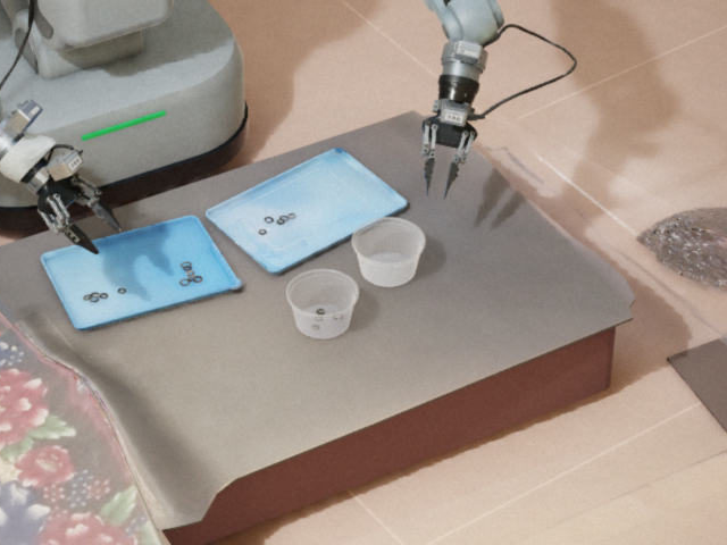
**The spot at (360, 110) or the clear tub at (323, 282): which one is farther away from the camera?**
That would be the spot at (360, 110).

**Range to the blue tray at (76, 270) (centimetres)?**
Approximately 465 centimeters.

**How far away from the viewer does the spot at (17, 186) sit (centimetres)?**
Somewhere near 487 centimeters.

